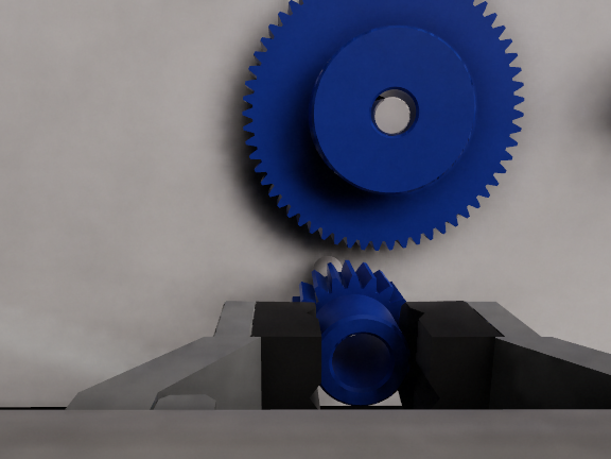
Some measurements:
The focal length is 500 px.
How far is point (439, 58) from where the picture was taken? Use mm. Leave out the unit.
99
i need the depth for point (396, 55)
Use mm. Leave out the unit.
98
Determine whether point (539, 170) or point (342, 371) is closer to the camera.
point (342, 371)
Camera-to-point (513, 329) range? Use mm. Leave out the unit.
69
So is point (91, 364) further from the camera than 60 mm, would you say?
Yep.
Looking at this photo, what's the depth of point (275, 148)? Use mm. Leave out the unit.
111
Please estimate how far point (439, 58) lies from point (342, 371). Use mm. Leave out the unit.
63
